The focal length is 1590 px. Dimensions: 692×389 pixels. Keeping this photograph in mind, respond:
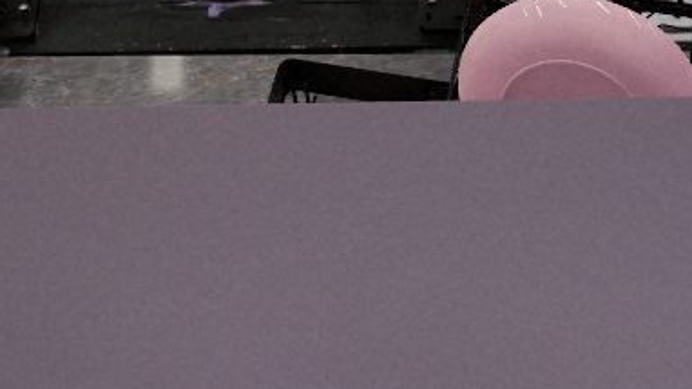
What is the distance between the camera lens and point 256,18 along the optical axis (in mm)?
1718

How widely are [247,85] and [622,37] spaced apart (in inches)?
22.88

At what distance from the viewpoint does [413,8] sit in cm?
171.6

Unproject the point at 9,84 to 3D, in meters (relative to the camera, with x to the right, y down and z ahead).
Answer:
(-0.351, -0.116, 1.687)

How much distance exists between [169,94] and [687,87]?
25.53 inches

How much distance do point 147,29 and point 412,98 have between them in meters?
0.313

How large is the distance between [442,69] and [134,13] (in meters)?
0.341

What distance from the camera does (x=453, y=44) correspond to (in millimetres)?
1686

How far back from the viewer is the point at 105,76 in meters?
1.686

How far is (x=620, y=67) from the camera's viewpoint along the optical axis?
1.187 meters

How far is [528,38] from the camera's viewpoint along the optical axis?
3.944 feet

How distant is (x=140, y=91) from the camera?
5.490 ft

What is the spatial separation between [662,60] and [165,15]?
27.58 inches

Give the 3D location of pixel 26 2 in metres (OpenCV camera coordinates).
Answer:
(-0.343, -0.206, 1.728)

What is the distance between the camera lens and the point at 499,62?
1224mm

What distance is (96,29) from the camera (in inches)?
67.75

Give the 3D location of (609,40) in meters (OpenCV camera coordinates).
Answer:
(0.197, -0.115, 1.180)
